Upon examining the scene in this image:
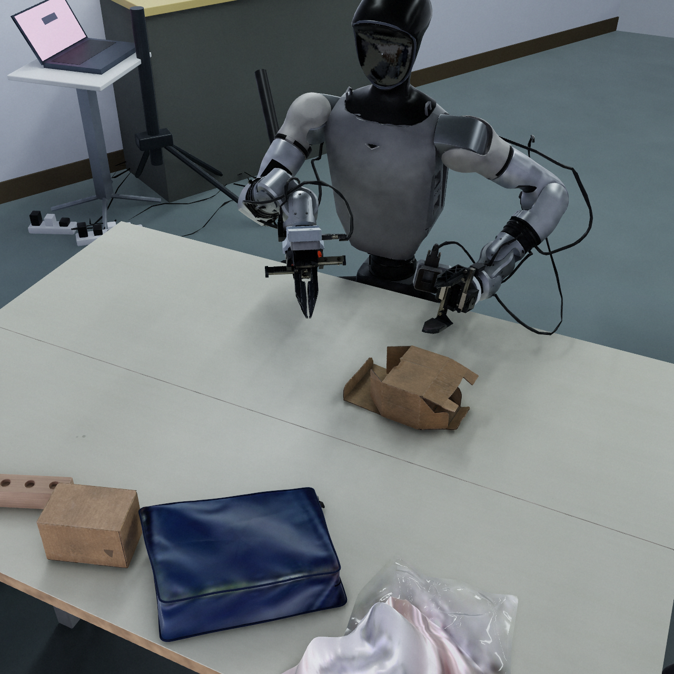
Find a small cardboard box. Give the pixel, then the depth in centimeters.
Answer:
[408, 401], 116.1 centimeters

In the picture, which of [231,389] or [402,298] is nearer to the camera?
[231,389]

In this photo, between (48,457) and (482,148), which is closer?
(48,457)

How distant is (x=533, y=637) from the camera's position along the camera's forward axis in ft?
3.015

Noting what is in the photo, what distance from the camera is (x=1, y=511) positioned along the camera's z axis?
1056 mm

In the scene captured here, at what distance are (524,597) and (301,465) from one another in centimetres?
34.6

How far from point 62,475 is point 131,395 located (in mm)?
177

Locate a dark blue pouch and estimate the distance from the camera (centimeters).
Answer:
(243,536), 96.0 centimeters

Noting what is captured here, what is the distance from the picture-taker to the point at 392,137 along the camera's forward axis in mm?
1348

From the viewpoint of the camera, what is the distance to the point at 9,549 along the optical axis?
1.007 meters

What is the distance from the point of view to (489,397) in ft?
4.093

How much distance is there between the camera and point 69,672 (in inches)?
67.09

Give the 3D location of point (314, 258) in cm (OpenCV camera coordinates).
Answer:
(-3.3, -11.6, 119.6)

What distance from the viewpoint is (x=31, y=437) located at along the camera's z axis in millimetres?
1167

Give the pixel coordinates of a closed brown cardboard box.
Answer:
[77,534]

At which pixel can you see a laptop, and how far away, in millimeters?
(79, 62), 2755 millimeters

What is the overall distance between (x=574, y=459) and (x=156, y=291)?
0.787 m

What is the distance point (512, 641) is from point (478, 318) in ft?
2.059

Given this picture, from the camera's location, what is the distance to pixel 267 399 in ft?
4.063

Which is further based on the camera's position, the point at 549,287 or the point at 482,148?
the point at 549,287

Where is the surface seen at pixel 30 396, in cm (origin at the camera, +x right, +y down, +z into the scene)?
(-47.1, 9.1, 123.8)
